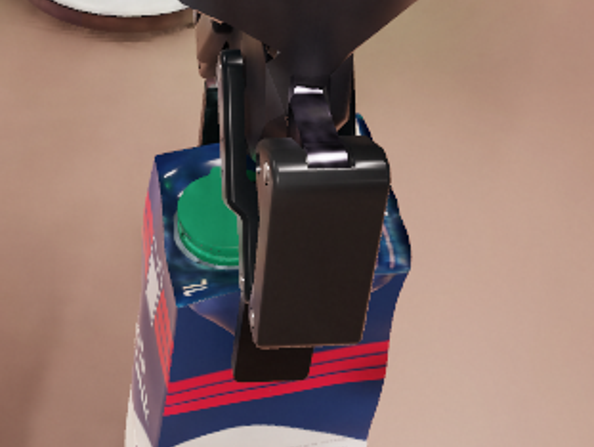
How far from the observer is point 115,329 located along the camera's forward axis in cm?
60.1

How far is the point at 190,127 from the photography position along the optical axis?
0.71 meters

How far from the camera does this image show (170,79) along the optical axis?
2.423 ft

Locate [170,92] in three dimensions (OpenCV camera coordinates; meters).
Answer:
(-0.072, -0.075, 0.730)

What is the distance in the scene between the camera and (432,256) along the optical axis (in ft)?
2.17

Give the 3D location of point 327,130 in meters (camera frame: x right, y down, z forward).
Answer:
(0.007, -0.022, 0.305)

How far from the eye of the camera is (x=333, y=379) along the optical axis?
40.7cm

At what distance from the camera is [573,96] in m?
0.77

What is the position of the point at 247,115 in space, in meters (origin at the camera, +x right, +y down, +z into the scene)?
(-0.013, -0.028, 0.337)

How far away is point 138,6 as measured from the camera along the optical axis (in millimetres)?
749

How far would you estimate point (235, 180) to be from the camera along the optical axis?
33.4 cm

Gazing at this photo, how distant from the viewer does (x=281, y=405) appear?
411 millimetres

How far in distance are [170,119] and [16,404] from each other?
212 millimetres
